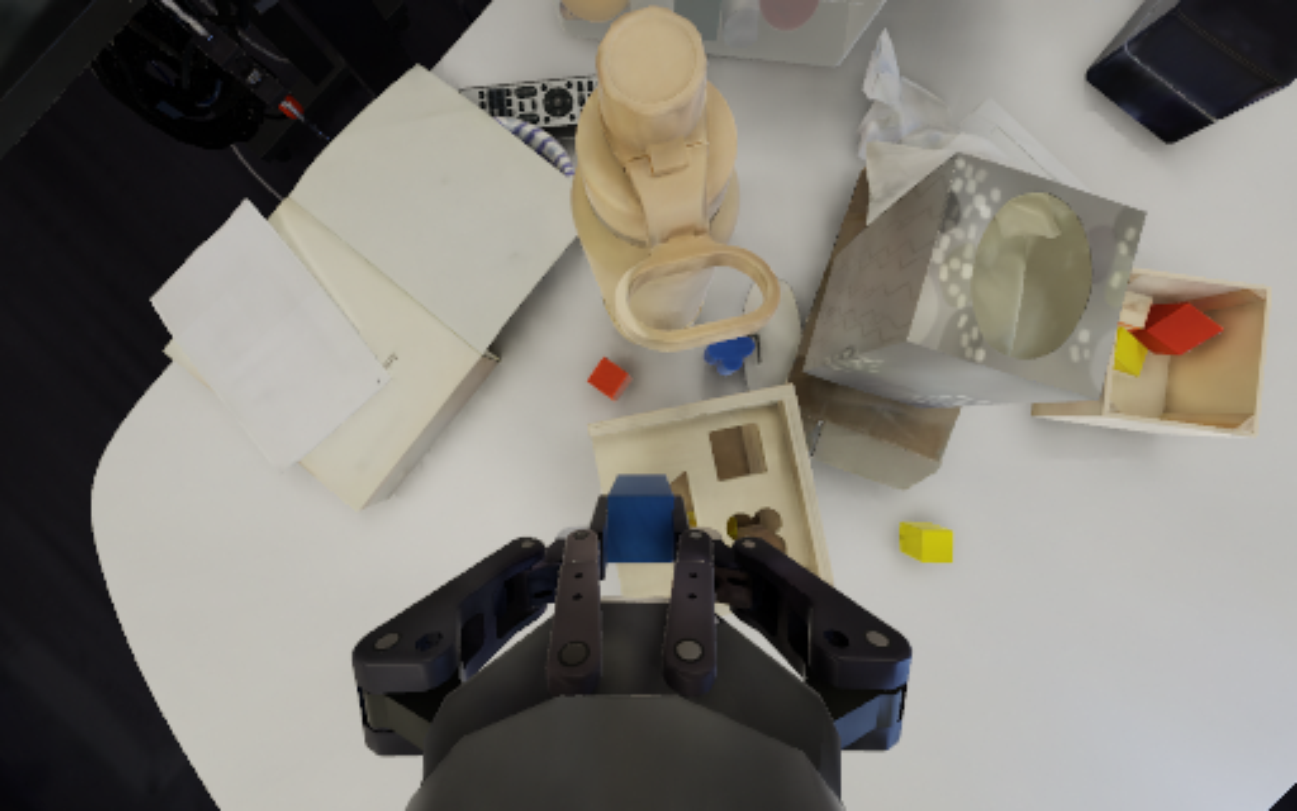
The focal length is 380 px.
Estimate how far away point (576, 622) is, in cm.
9.3
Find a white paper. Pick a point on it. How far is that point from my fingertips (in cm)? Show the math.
Where the fingertips would meet: pixel (640, 518), depth ~ 18.7 cm
White paper: pixel (279, 358), depth ~ 35.3 cm
Ahead = object depth - fingertip depth = 35.3 - 18.7 = 16.6 cm
Right of the fingertips ~ -33.8 cm
Down from the fingertips ~ -9.7 cm
Total distance = sqrt(ahead**2 + right**2 + down**2) = sqrt(16.6**2 + (-33.8)**2 + (-9.7)**2) = 38.9 cm
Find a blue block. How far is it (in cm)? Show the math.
Pixel: (629, 505)
Edge pixels: (607, 518), (671, 518)
Size in pixels = 671 - 607 = 64 px
True size ~ 2.8 cm
Distance from the camera = focal length * true size / size in pixels = 380 * 2.8 / 64 = 16.6 cm
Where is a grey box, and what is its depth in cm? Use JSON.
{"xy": [1042, 323], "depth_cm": 20.7}
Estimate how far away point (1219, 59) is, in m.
0.329
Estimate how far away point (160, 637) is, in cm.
39.2
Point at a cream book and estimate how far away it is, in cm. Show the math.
Pixel: (391, 209)
Edge pixels: (283, 202), (493, 369)
Size in pixels = sqrt((493 - 283)**2 + (369 - 202)**2) = 268 px
True size ~ 24.8 cm
Distance from the camera = focal length * true size / size in pixels = 380 * 24.8 / 268 = 35.2 cm
